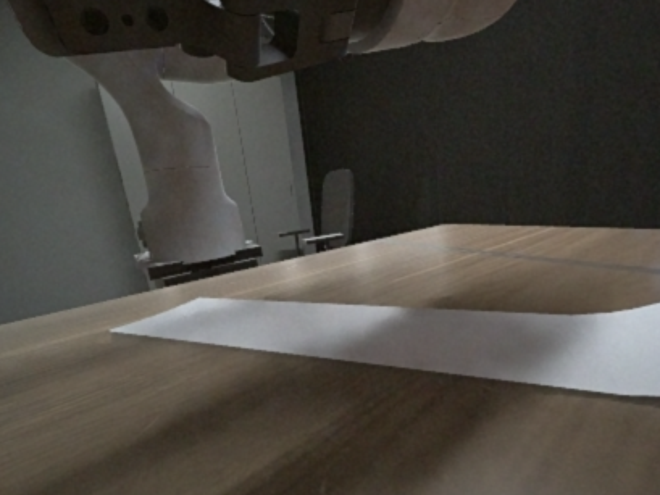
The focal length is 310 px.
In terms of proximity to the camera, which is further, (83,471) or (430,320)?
(430,320)

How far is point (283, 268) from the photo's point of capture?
1.386 feet

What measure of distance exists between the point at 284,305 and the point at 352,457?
0.553ft

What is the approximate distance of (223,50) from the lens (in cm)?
10.5

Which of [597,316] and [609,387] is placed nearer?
[609,387]

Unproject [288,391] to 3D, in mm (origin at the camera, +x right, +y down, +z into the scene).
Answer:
(-20, 72, 149)

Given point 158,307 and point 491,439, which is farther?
point 158,307

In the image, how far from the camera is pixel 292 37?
0.12 meters

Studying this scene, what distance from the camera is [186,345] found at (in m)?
0.22

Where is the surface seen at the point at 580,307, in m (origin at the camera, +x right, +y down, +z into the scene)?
(0.170, 0.042, 0.196)

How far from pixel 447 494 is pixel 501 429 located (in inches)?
1.39

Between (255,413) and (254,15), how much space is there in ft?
0.49

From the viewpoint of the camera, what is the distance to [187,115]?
47.7cm

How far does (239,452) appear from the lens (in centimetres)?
11.5

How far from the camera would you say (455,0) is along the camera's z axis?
20.0 cm

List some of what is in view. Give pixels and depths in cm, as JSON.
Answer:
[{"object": "white paper strip", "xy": [538, 347], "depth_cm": 15.2}]

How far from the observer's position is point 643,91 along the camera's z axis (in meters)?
1.14

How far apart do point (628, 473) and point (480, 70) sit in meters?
1.99
